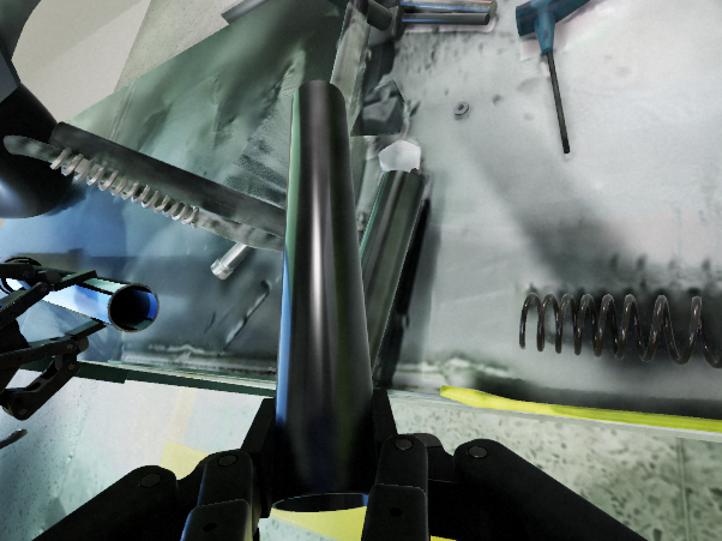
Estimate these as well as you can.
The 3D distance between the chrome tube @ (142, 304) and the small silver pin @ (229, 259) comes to 3.6in.
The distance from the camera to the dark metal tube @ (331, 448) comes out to 4.9in.
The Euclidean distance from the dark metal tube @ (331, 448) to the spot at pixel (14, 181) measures 28.7in.
